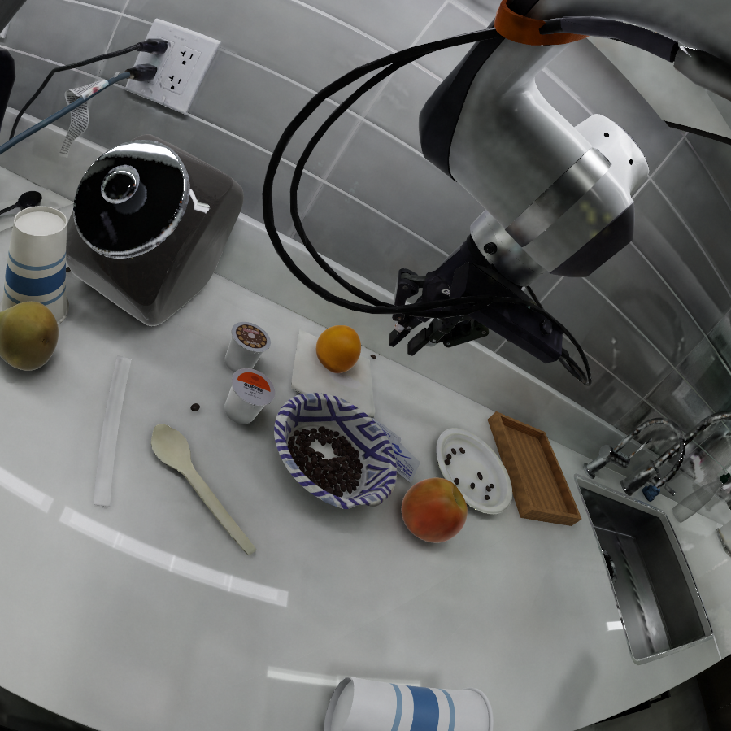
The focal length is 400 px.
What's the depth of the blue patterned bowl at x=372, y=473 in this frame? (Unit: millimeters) ~458 millimeters
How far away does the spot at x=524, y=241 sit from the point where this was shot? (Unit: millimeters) ~261 millimeters
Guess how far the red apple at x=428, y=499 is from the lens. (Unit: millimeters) ~417 millimeters
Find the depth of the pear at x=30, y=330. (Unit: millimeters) ~274 millimeters
